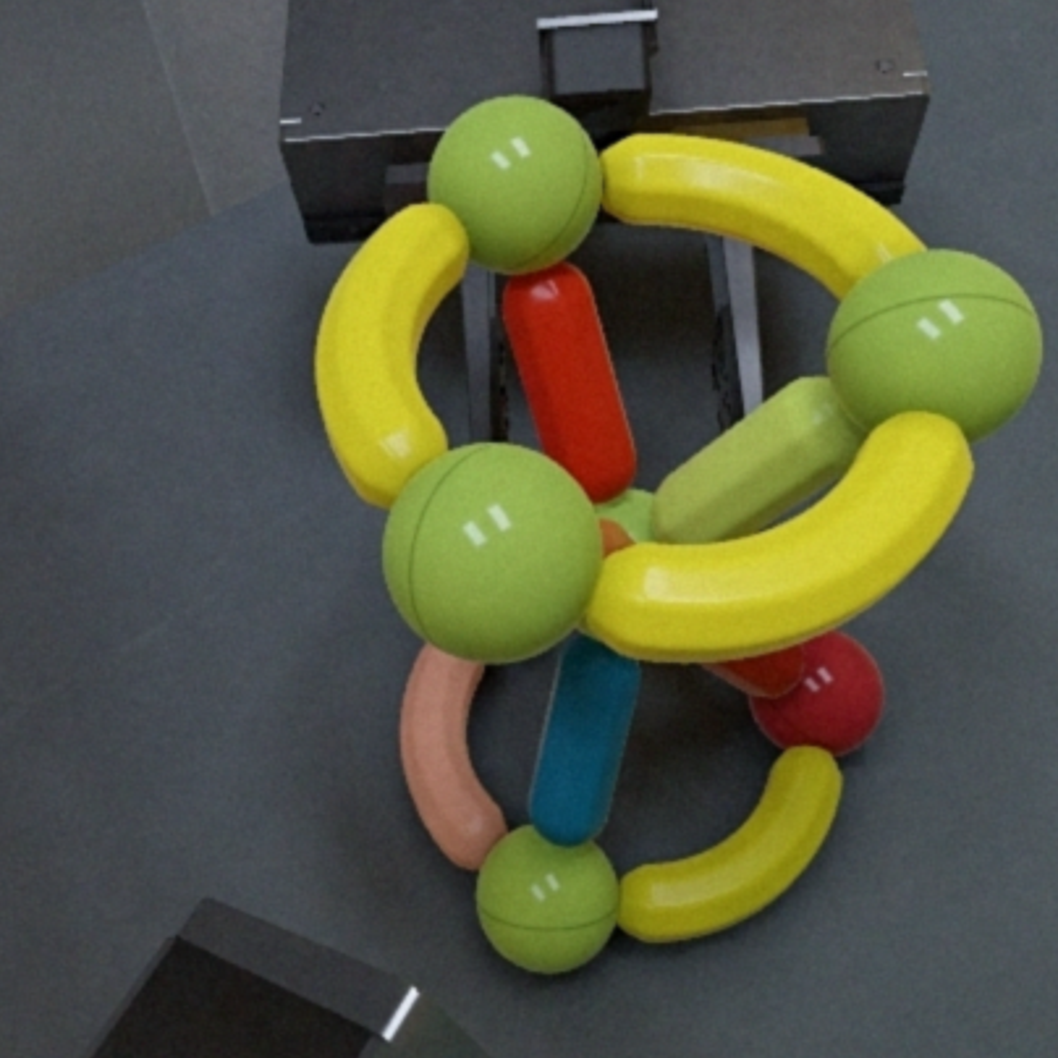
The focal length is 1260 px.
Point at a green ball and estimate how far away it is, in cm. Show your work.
Position in the image: (941, 346)
Endpoints: (927, 413), (945, 249)
Size in the image = sqrt((945 - 927)**2 + (413 - 249)**2) = 165 px
Actual size ~ 2.8 cm
Depth = focal length * actual size / size in the image = 1260 * 2.8 / 165 = 21.4 cm
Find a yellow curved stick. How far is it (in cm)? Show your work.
Position in the image: (755, 577)
Endpoints: (609, 646), (974, 467)
Size in the image = sqrt((974 - 609)**2 + (646 - 467)**2) = 407 px
Actual size ~ 6.5 cm
Depth = focal length * actual size / size in the image = 1260 * 6.5 / 407 = 20.1 cm
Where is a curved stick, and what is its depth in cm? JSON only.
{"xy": [454, 823], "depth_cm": 31.0}
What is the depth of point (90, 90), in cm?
191.9
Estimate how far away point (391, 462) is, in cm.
19.9
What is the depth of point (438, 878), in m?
0.33
